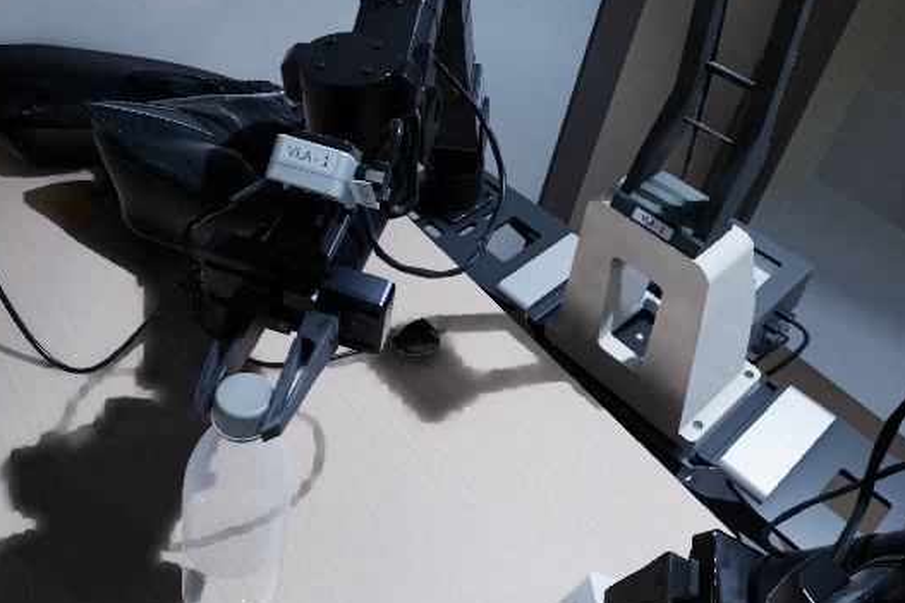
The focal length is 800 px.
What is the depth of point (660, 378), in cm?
78.0
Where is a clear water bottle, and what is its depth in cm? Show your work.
Pixel: (227, 591)
Edge pixels: (182, 523), (286, 537)
Apparent size = sqrt((286 - 182)**2 + (537 - 523)**2) = 105 px
Actual size ~ 5.7 cm
Depth = focal length * actual size / apparent size = 800 * 5.7 / 105 = 43.4 cm
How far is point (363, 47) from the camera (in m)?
0.452
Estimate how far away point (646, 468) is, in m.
0.699
